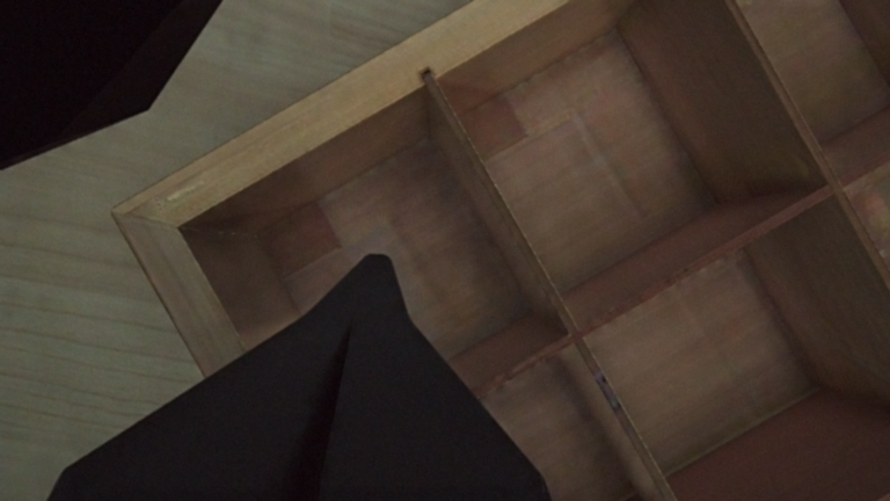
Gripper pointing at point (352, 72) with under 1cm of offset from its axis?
no

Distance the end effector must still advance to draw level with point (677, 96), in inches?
Roughly 3.5in ahead of the tips.

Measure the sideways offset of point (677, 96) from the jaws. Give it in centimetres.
Just about 8.4cm right.

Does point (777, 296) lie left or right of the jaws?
Right, judging by the image.

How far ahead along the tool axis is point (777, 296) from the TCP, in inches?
Roughly 2.4in.

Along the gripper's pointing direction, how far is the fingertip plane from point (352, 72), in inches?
1.9in more.

